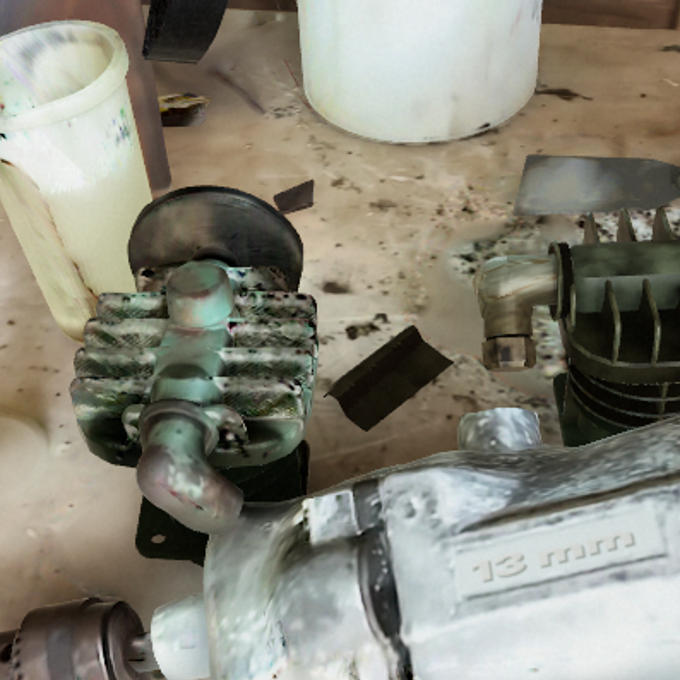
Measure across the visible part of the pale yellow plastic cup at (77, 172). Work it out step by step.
Actual size: about 8.1 cm
Endpoints: (5, 207), (138, 143)
Size in the image = sqrt((138 - 5)^2 + (207 - 143)^2) = 148 px
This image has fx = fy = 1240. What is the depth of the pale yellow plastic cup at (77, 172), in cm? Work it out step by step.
Depth = focal length * actual size / size in the image = 1240 * 8.1 / 148 = 67.9 cm
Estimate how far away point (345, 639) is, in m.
0.45
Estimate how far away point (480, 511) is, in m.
0.46
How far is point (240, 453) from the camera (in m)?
0.53
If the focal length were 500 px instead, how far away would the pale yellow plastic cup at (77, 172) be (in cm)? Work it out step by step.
Depth = focal length * actual size / size in the image = 500 * 8.1 / 148 = 27.4 cm
